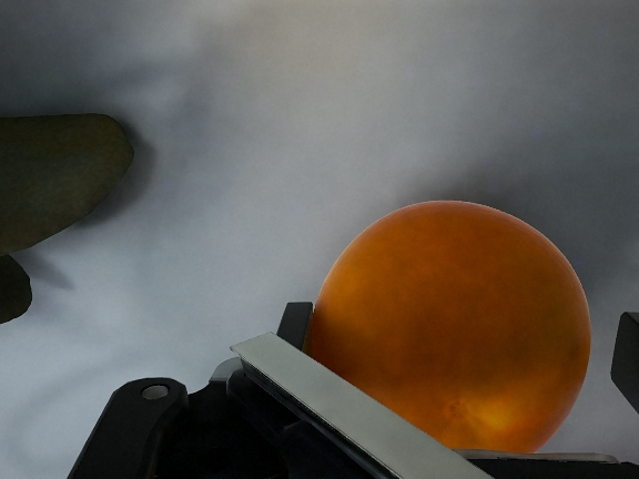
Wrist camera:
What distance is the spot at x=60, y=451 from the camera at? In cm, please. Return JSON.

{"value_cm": 21.6}

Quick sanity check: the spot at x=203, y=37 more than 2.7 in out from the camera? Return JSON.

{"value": true}

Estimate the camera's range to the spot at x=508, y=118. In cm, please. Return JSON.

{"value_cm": 16.6}

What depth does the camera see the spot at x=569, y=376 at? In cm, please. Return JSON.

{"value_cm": 12.6}

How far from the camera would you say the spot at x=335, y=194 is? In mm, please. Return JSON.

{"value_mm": 177}

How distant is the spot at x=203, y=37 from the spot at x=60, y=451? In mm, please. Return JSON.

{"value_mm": 160}

